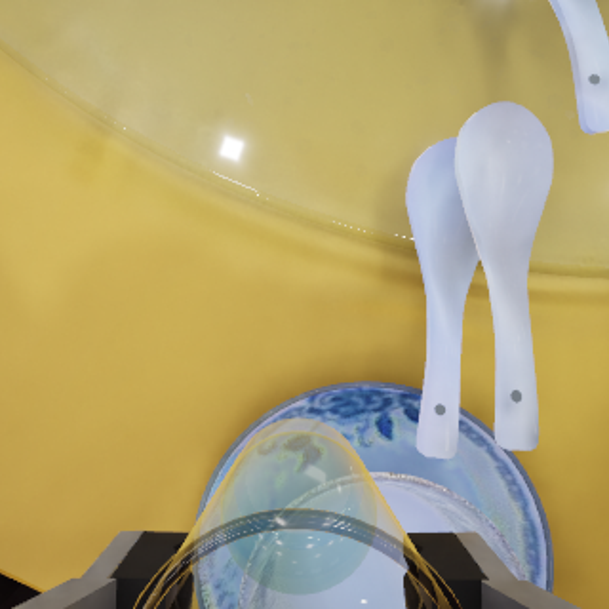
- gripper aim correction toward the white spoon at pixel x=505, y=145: right by 84 millimeters and up by 123 millimeters
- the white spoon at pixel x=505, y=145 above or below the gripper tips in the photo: above
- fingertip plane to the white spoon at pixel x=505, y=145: 70 millimeters
